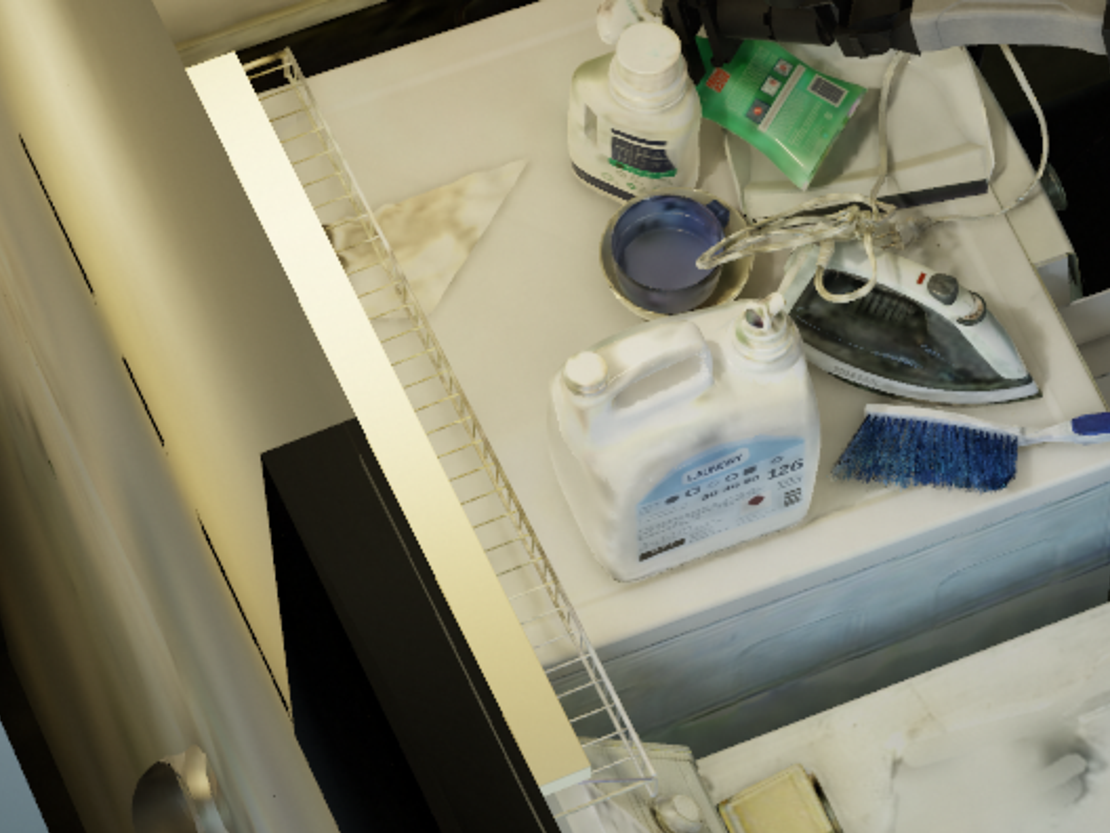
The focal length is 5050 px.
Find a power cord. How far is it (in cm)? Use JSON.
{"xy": [905, 238], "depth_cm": 472.6}
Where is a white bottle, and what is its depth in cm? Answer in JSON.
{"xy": [646, 154], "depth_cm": 467.3}
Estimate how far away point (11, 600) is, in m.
5.413
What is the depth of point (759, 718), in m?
4.783
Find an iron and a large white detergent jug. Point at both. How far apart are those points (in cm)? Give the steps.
Iron: pixel (854, 331), depth ≈ 462.3 cm
Large white detergent jug: pixel (665, 463), depth ≈ 442.9 cm
Difference in the image plane ≈ 21.2 cm
Depth difference = 462.3 − 442.9 = 19.4 cm
Straight-line distance = √(difference in the image plane² + depth difference²) = √(21.2² + 19.4²) = 28.7 cm
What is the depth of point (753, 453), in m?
4.457
